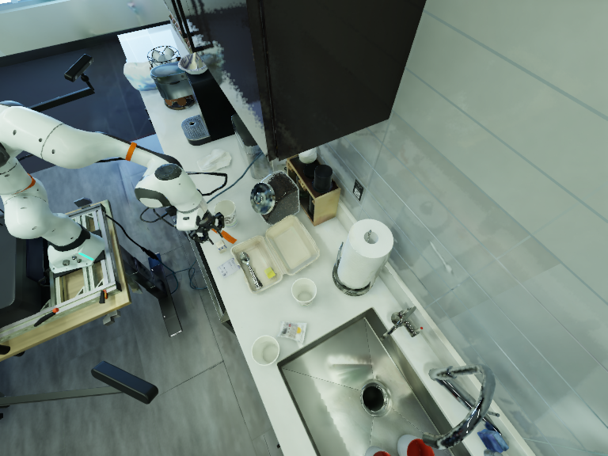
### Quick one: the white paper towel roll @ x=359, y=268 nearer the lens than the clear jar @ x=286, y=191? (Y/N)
Y

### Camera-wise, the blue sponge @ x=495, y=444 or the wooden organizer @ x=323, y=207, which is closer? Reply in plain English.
It's the blue sponge.

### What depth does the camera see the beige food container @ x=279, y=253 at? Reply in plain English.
Around 1145 millimeters.

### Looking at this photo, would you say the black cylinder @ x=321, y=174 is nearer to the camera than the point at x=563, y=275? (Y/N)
N

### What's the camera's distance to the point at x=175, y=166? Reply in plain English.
Its depth is about 783 millimeters.

